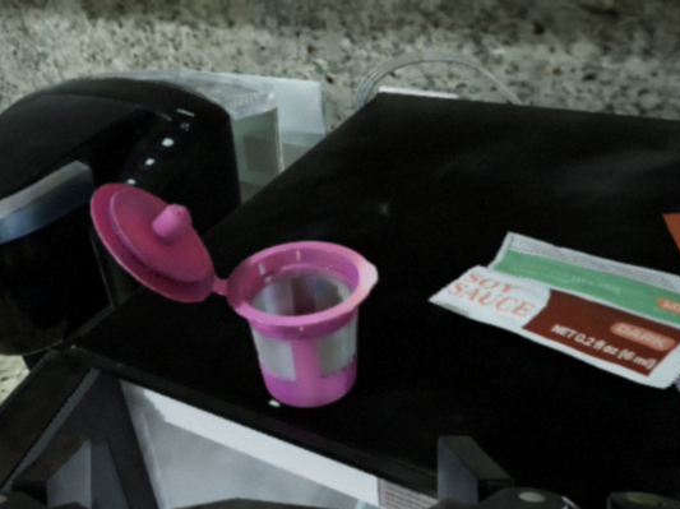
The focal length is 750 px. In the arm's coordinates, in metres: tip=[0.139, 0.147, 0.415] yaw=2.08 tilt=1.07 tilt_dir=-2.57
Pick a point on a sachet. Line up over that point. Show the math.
Sachet: at (606, 341)
Where the gripper would land: below the image
Gap right in the image: about 0.120 m
Gap up in the image: about 0.079 m
Image right, in the arm's axes = (cos(yaw), sin(yaw)) = (cos(2.08), sin(2.08)) = (-0.487, 0.873)
Image up, in the arm's axes = (-sin(yaw), cos(yaw)) = (-0.873, -0.487)
Move = gap right * image right + gap up * image up = 0.120 * (-0.487, 0.873) + 0.079 * (-0.873, -0.487) = (-0.127, 0.066) m
Target = tip + move = (0.139, 0.147) + (-0.127, 0.066) = (0.012, 0.213) m
Distance to move = sqrt((-0.127)^2 + 0.066^2) = 0.143 m
Lined up to begin with (within 0.02 m)? 0.143 >= 0.02, so no
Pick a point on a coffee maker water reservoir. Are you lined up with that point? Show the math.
Coffee maker water reservoir: at (263, 120)
Where the gripper would land: below the image
Gap right in the image: about -0.012 m
Gap up in the image: about 0.373 m
Image right, in the arm's axes = (cos(yaw), sin(yaw)) = (cos(2.08), sin(2.08)) = (-0.487, 0.873)
Image up, in the arm's axes = (-sin(yaw), cos(yaw)) = (-0.873, -0.487)
Move = gap right * image right + gap up * image up = -0.012 * (-0.487, 0.873) + 0.373 * (-0.873, -0.487) = (-0.320, -0.192) m
Target = tip + move = (0.139, 0.147) + (-0.320, -0.192) = (-0.181, -0.045) m
Distance to move = sqrt((-0.320)^2 + (-0.192)^2) = 0.373 m
Lined up (within 0.02 m)? 0.373 >= 0.02, so no
